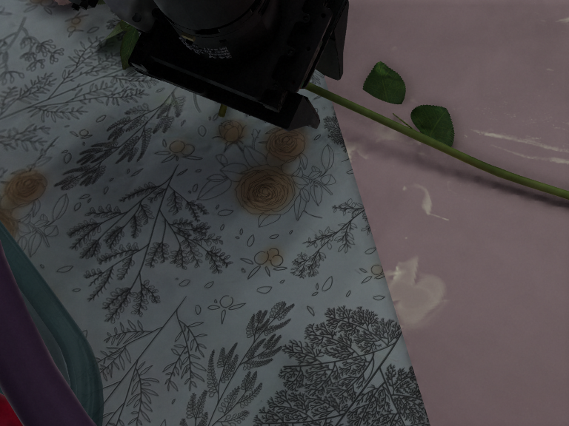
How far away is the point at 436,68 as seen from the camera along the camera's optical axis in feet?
2.04

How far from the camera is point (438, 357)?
0.50m

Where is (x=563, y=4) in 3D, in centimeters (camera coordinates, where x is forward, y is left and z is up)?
(65.2, -21.1, 15.8)

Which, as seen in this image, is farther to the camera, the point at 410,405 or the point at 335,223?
the point at 335,223

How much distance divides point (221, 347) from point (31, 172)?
18.7cm

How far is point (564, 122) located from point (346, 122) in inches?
5.87

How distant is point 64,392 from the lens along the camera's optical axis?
0.10 m

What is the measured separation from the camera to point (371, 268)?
533 millimetres

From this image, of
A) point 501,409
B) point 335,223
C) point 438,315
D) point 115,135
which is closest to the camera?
point 501,409

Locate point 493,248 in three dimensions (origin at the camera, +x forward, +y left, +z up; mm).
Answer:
(536, -130, -22)

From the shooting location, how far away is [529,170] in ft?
1.86

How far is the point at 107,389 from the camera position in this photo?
49.5 cm

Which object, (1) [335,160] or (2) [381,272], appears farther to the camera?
(1) [335,160]

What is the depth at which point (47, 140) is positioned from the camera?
23.55 inches

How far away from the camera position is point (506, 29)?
2.101ft

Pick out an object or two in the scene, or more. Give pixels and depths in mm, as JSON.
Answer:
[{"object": "pink rose stem", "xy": [437, 125], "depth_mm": 583}]

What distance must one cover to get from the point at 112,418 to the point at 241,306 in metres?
0.10

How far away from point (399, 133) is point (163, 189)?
16.5 cm
